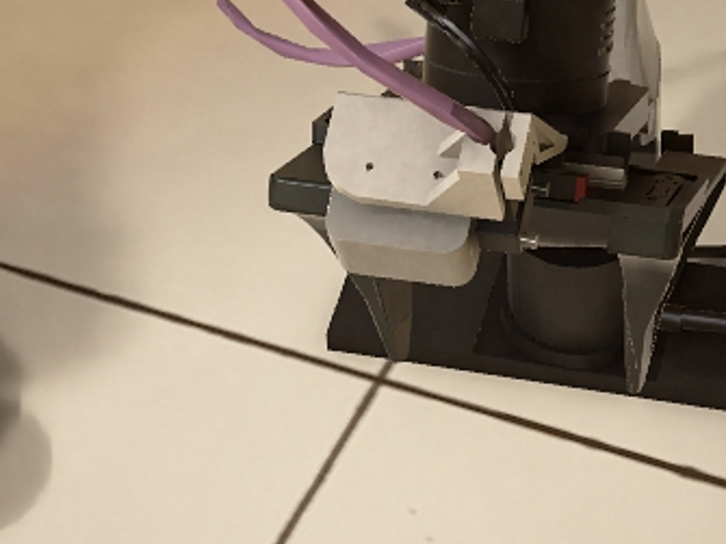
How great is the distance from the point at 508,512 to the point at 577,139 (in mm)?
464

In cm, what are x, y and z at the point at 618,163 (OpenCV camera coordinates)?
(7.5, -3.2, 113.2)

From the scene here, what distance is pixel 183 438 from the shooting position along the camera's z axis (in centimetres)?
162.2

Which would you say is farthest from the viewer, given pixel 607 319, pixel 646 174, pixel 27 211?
pixel 27 211

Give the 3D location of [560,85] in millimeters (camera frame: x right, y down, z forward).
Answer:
(59, -56, 1153)

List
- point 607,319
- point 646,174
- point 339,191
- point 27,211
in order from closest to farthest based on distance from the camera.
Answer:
point 339,191 → point 646,174 → point 607,319 → point 27,211

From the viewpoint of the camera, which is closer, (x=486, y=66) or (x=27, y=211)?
(x=486, y=66)

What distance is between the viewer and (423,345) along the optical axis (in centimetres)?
163.8

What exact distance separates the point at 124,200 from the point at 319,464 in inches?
7.28

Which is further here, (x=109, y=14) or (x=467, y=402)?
(x=109, y=14)

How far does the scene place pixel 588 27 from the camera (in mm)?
1153

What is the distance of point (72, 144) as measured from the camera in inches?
68.94

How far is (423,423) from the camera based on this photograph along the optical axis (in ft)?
5.319

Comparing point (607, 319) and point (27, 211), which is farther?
point (27, 211)

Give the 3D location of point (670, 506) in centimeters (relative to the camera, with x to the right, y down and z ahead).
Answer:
(12.7, 9.7, 158.3)

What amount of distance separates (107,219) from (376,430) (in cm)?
17.8

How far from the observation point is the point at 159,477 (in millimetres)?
1608

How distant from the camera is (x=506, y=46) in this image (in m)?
1.148

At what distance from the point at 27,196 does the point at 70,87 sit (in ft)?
0.237

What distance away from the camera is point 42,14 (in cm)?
181.4

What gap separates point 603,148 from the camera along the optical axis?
113.6cm

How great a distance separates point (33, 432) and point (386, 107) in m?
0.562

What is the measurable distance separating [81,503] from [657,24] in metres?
0.381
